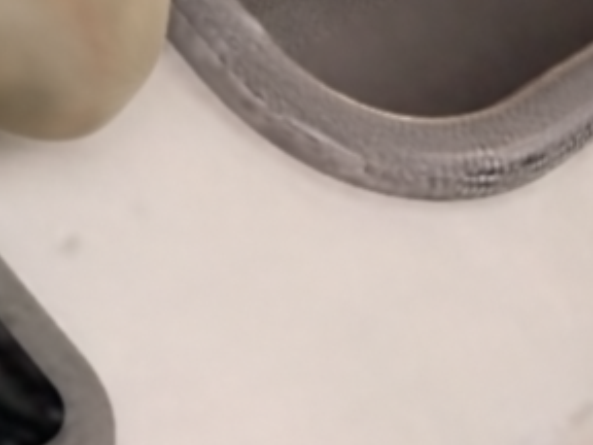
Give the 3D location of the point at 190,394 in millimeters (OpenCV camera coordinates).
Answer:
(-14, 23, 371)

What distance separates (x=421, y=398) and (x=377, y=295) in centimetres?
1.7

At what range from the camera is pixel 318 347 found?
15.16 inches

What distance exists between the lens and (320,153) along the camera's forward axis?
40.0cm

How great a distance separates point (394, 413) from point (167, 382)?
0.034 meters

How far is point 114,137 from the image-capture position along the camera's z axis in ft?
1.277

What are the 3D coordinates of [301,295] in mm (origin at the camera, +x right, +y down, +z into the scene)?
(1, 10, 389)

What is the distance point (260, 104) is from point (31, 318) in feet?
0.183

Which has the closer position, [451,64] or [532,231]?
[532,231]

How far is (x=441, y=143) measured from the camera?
0.408 m

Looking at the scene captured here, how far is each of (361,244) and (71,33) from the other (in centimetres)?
6.5

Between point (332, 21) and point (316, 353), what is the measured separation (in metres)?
0.144

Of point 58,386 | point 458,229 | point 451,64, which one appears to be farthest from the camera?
point 451,64

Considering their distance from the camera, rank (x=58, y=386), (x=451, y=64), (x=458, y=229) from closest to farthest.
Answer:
(x=58, y=386)
(x=458, y=229)
(x=451, y=64)

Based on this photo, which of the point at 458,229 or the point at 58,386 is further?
the point at 458,229

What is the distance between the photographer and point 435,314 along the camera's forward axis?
397 millimetres

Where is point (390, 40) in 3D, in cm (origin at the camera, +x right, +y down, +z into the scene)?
(1.7, -3.4, 52.1)

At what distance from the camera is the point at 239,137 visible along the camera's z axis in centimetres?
39.9

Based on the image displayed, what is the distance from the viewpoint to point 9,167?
0.378m

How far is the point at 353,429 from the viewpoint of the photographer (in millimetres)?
380

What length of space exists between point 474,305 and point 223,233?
39 millimetres

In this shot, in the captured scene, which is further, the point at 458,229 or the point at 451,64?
the point at 451,64

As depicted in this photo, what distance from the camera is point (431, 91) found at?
1.701 feet
